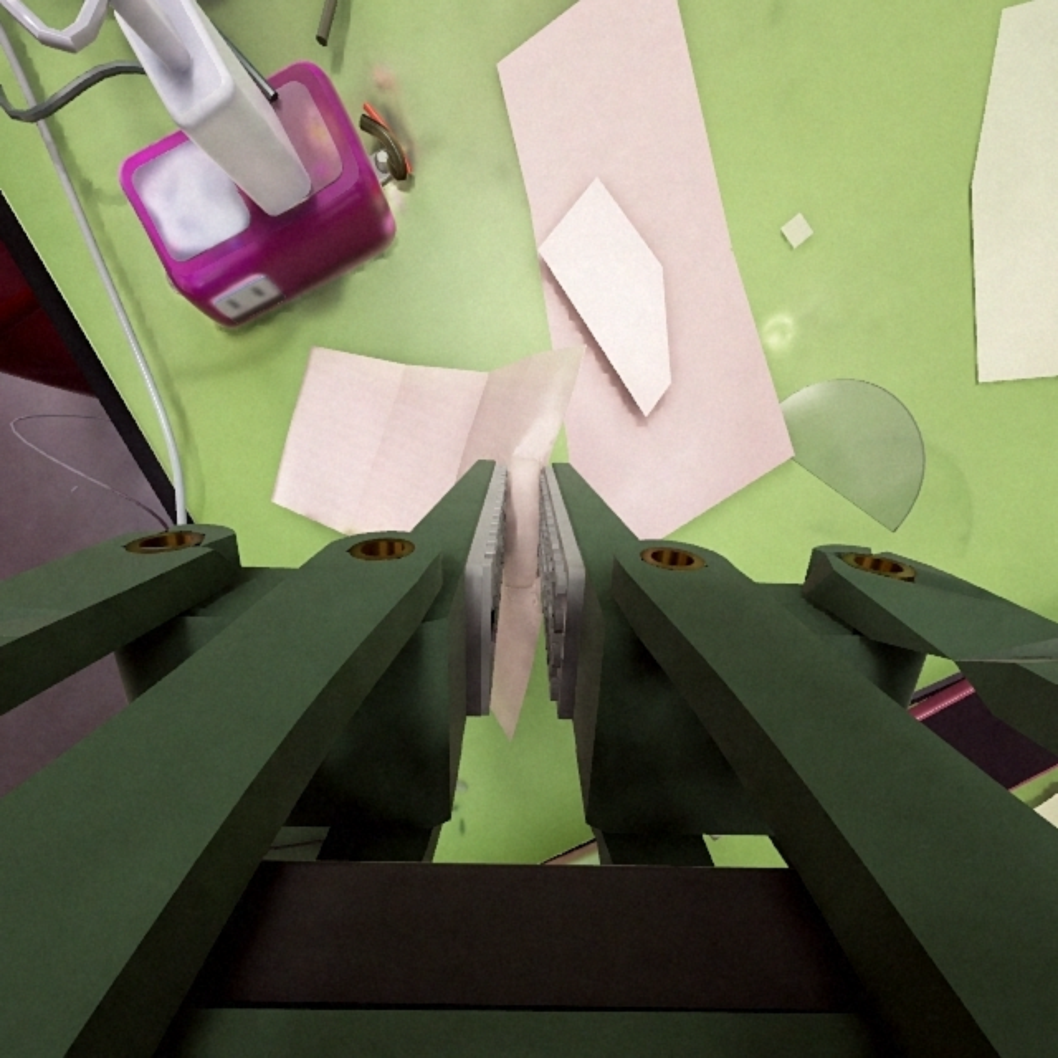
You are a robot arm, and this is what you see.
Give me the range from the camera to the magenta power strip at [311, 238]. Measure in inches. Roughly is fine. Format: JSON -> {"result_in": 8}
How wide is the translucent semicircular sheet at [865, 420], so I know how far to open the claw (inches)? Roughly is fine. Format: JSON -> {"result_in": 2}
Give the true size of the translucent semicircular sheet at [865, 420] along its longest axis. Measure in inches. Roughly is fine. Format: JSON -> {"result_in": 3}
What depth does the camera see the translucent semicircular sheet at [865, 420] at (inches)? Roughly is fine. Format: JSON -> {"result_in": 10}
